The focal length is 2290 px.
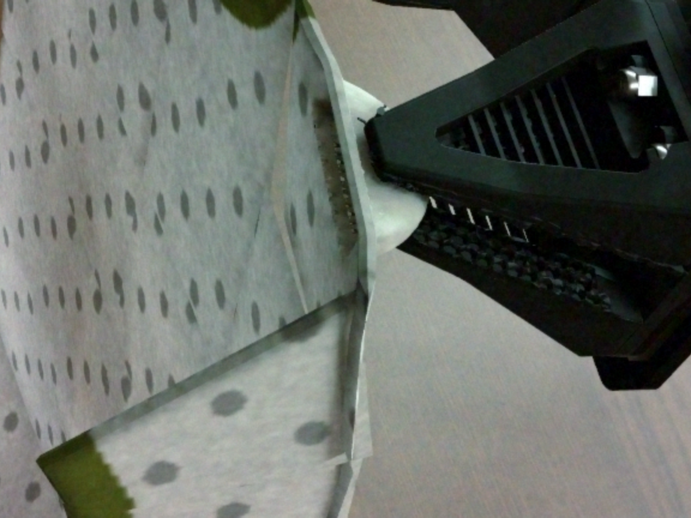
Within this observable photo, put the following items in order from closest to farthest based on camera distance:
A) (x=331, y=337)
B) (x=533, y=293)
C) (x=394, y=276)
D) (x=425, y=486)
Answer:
(x=331, y=337) < (x=533, y=293) < (x=425, y=486) < (x=394, y=276)

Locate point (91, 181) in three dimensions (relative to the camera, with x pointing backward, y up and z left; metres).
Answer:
(-0.761, 0.026, 0.084)

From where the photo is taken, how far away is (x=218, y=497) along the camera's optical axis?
54.1 centimetres

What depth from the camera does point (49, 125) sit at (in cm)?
80.7

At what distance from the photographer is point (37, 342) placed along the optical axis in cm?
87.2

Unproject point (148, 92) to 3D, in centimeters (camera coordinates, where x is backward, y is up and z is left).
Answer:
(-68.8, 5.0, 5.9)

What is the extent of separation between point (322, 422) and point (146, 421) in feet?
0.139

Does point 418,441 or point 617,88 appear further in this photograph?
point 418,441

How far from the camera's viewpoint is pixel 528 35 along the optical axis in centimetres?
60.1

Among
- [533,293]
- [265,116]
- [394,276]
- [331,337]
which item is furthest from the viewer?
[394,276]

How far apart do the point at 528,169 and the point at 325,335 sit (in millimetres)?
61

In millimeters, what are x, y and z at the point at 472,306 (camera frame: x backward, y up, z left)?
(-1068, -22, -59)

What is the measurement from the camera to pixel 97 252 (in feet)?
2.506

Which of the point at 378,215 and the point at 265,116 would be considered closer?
the point at 378,215

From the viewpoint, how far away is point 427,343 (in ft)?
3.438

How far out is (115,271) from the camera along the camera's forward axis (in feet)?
2.442

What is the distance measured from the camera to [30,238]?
0.856 m

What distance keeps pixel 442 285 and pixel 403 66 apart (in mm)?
150

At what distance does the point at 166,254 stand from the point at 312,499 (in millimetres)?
153

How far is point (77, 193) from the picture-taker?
0.781 metres

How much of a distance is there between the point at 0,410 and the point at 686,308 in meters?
0.426

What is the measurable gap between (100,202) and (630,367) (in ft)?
0.734

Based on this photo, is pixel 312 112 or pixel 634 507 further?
pixel 634 507
